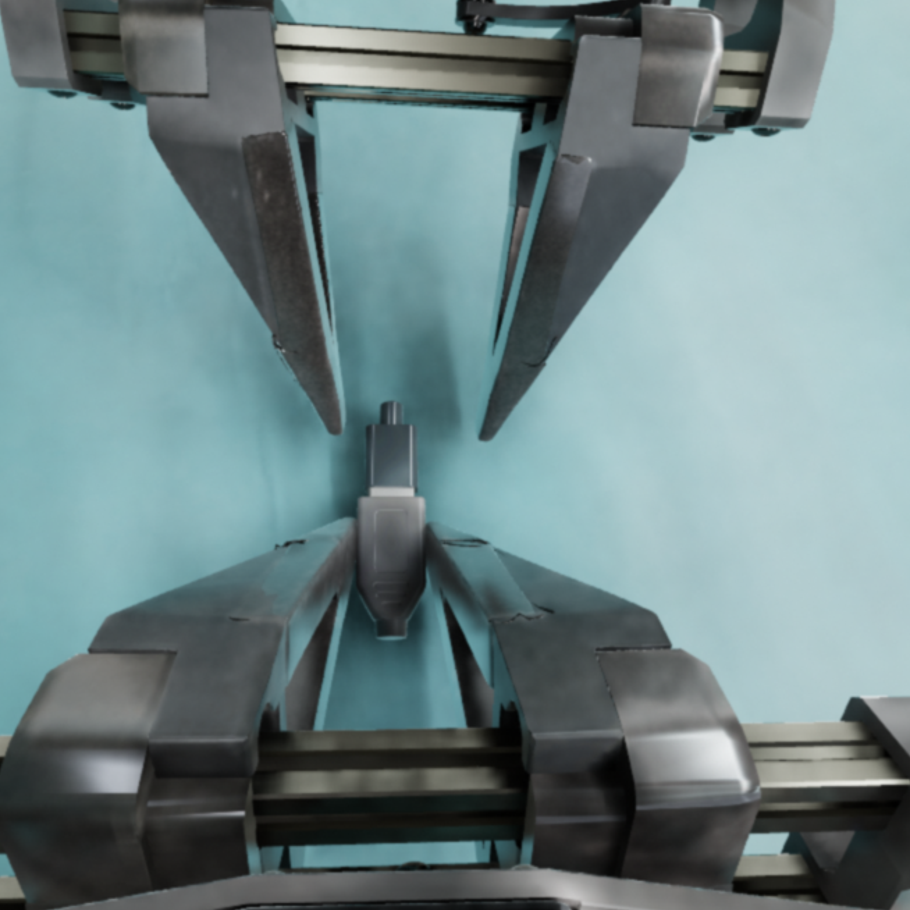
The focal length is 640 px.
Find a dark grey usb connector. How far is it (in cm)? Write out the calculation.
Location: (395, 558)
Endpoints: (391, 497), (391, 640)
Size in the image = 640 - 497 = 143 px
Real size ≈ 3.5 cm
Depth = focal length × real size / size in the image = 640 × 3.5 / 143 = 15.7 cm
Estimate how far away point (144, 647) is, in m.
0.085
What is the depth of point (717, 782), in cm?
7.3
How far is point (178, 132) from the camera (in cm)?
11.5
